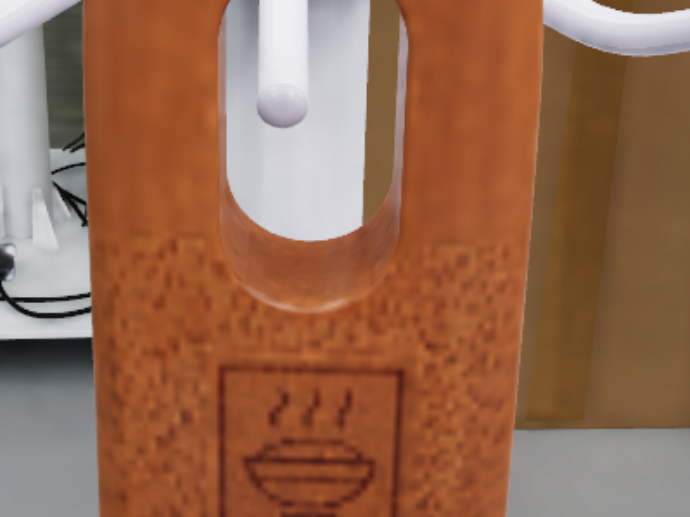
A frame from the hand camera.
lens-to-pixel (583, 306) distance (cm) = 205
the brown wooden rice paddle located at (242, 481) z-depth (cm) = 10
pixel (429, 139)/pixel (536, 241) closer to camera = pixel (429, 139)
